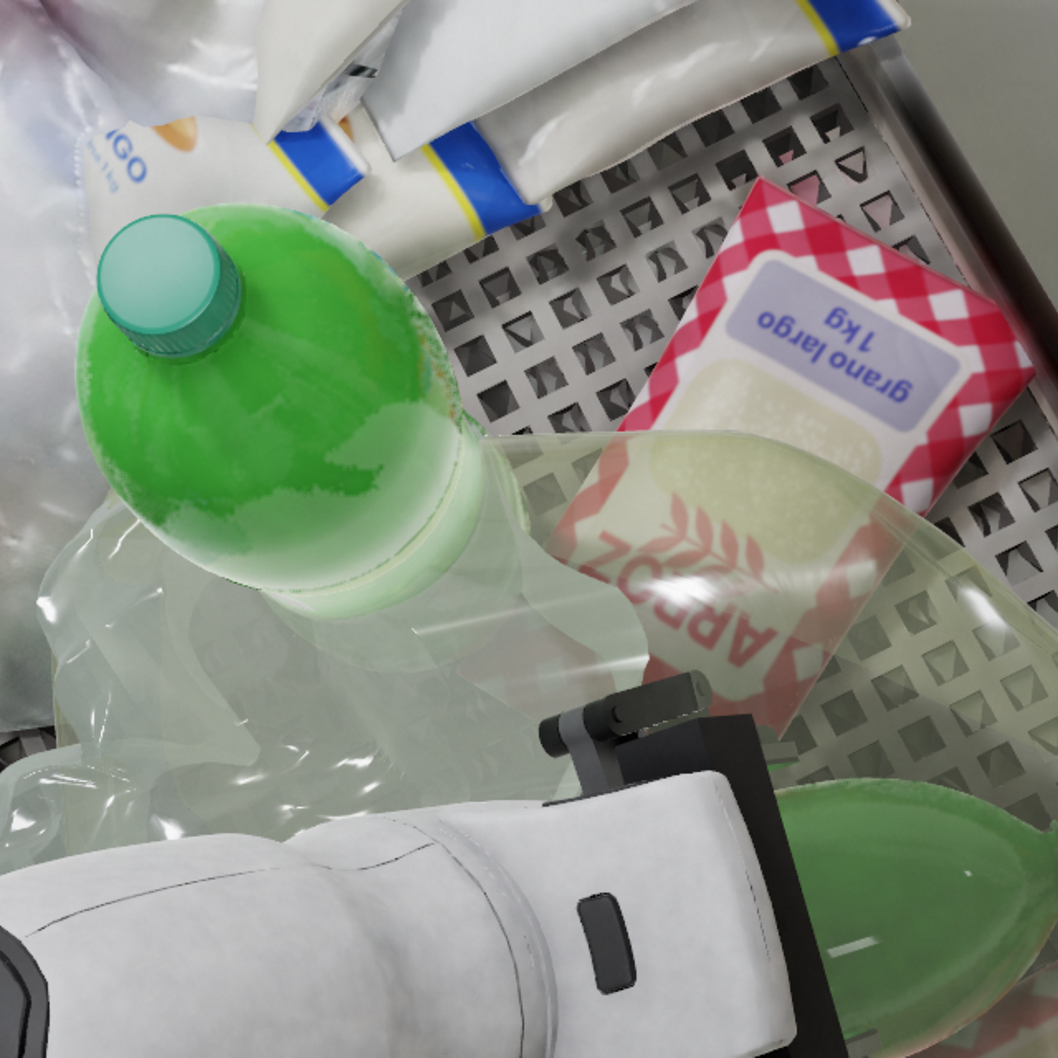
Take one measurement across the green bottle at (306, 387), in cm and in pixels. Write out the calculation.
Physical size ≈ 9.6 cm
Edge pixels: (147, 528), (413, 294)
Size in pixels = sqrt((413 - 147)^2 + (528 - 294)^2) = 354 px
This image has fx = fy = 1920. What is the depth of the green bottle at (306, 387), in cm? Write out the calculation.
Depth = focal length * physical size / size in pixels = 1920 * 9.6 / 354 = 52.1 cm
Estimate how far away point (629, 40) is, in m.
0.746
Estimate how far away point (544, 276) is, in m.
0.808
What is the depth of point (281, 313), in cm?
47.7
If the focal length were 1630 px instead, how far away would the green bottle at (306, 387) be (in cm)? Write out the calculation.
Depth = focal length * physical size / size in pixels = 1630 * 9.6 / 354 = 44.2 cm
